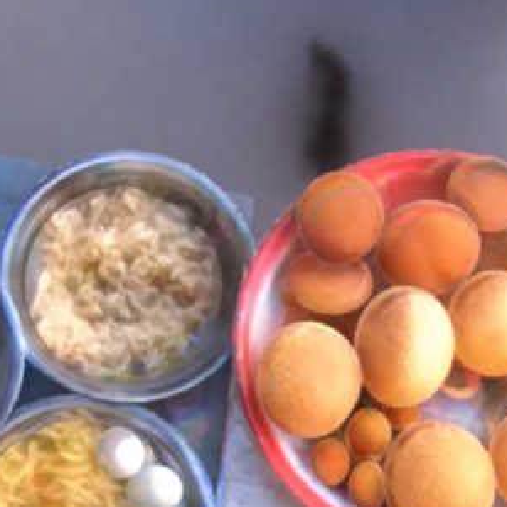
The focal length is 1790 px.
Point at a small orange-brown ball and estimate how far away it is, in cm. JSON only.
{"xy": [362, 432], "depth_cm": 150.9}
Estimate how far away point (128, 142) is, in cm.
250.2
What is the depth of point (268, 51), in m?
2.581
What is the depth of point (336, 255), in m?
1.543
